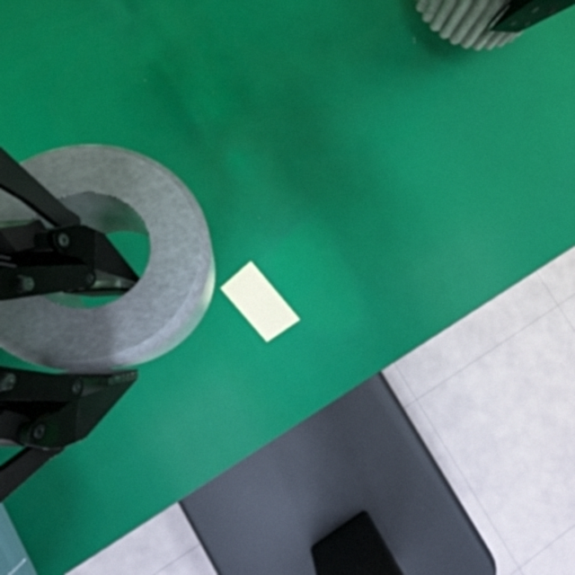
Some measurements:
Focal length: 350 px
How far is point x=506, y=359 located from point x=189, y=370 in millimetres? Just the number. -> 1216
Please compute the straight-line distance between point x=421, y=405 and point x=532, y=79. Answer in millimetres. Just the number. -> 1007
How far does point x=499, y=510 sit from point x=142, y=413 in millimetres? Just the number. -> 1301
I'd like to know which is nearer the camera: point x=532, y=79 or point x=499, y=510. -> point x=532, y=79
Tell me if point x=142, y=413 is nearer to the camera than 400 millimetres. Write 1 for yes and 0 for no. -> 1
